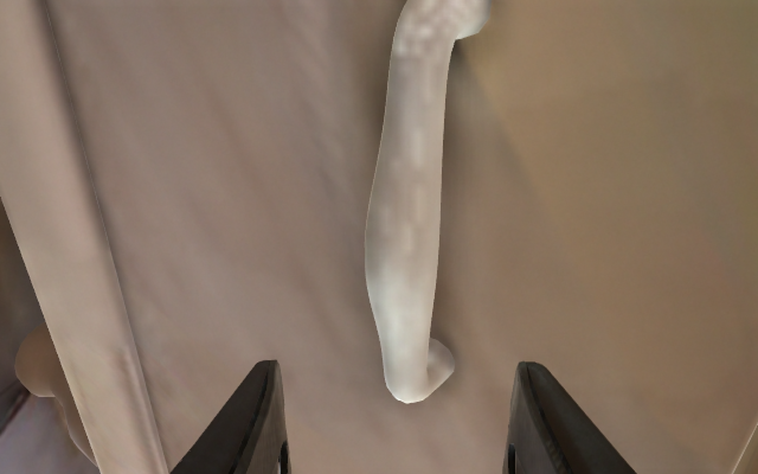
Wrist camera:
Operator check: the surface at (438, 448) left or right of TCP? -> Right, no doubt.
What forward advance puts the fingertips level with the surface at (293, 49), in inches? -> Approx. 2.9 in.
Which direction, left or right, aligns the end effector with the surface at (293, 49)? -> It's left for the surface at (293, 49).
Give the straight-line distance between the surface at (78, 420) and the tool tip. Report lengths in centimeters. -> 27.5 cm away.
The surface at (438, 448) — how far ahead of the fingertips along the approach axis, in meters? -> The surface at (438, 448): 0.054 m.
